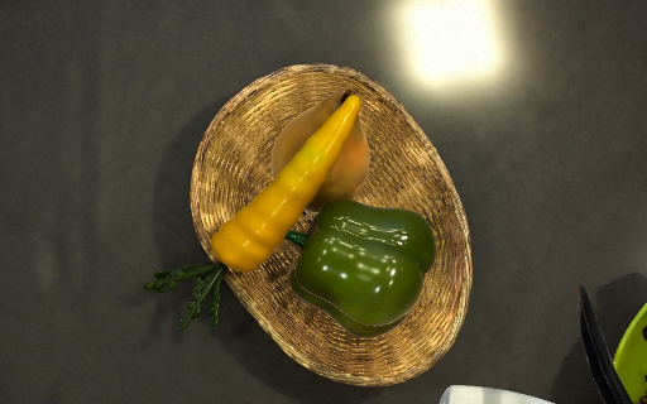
### How far does the yellow-orange carrot at [281, 198] lie from the point of view of this shot?
The yellow-orange carrot at [281, 198] lies at roughly 1.21 meters from the camera.

### From where this photo was taken, how far away is pixel [564, 70]?
The distance between the lens and pixel [564, 70] is 1.34 meters.

### Could you tell me how far apart pixel [310, 203] and the green bell pepper at [359, 275] really are?
The direct distance between pixel [310, 203] and the green bell pepper at [359, 275] works out to 0.07 meters.

### In three-dimensional space, how far apart are pixel [81, 71] and the yellow-orange carrot at [281, 198]?
The Euclidean distance from pixel [81, 71] to the yellow-orange carrot at [281, 198] measures 0.21 meters.

### What distance is the green bell pepper at [359, 275] from the camera at?
The green bell pepper at [359, 275] sits 1.22 meters from the camera.

### distance camera pixel [310, 203]
Pixel [310, 203] sits 1.26 meters from the camera.

